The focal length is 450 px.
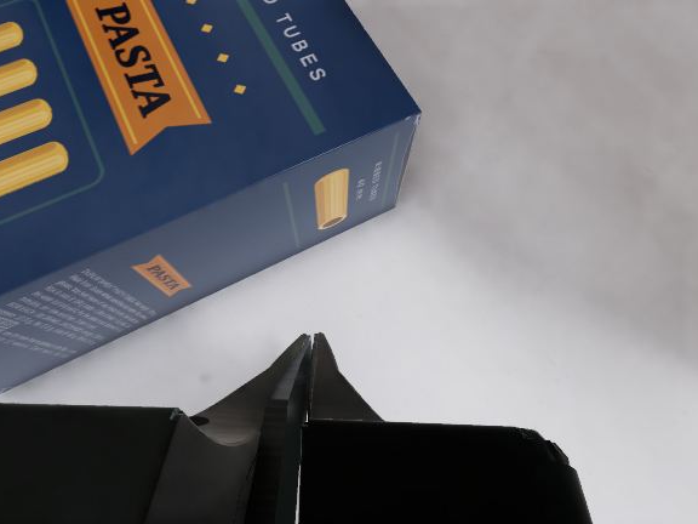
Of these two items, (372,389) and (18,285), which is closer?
(18,285)

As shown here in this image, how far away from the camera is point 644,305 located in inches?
8.33

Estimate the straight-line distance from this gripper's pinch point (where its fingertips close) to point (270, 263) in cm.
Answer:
7.2

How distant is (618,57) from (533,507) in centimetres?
30.0

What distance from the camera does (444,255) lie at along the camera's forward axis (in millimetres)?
217

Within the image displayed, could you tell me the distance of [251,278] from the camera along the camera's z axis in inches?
8.28

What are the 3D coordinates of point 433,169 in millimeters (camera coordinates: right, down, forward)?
(43, -47, 233)

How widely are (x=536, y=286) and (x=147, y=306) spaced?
172mm

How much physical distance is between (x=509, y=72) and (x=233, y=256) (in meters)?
0.19

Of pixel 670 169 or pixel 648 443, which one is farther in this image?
pixel 670 169

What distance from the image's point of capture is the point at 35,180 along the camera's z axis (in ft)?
0.47

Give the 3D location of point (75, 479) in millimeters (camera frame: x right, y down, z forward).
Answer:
(-19, 15, 31)

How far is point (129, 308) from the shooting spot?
177 mm

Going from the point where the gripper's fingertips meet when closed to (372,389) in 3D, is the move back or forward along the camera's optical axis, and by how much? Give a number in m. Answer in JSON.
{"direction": "forward", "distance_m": 0.052}

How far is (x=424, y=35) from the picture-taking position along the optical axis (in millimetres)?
262

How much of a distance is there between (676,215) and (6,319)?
0.941ft

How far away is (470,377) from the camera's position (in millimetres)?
198

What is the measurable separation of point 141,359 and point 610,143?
0.834 ft

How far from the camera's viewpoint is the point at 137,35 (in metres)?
0.16

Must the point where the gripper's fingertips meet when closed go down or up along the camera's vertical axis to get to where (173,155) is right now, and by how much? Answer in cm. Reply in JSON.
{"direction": "up", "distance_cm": 5.5}

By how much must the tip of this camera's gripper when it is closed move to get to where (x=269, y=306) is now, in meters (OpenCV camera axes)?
(-0.025, -0.001, 0.063)

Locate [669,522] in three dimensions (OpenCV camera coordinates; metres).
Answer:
(0.127, 0.103, 0.182)

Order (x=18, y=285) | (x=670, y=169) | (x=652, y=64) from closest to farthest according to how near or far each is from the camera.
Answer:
(x=18, y=285) < (x=670, y=169) < (x=652, y=64)

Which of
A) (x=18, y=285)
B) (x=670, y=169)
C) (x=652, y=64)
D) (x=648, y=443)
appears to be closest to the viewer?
(x=18, y=285)

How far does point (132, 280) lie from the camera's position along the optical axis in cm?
16.0

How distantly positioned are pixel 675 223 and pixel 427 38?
0.16 m

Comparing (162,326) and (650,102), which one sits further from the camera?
(650,102)
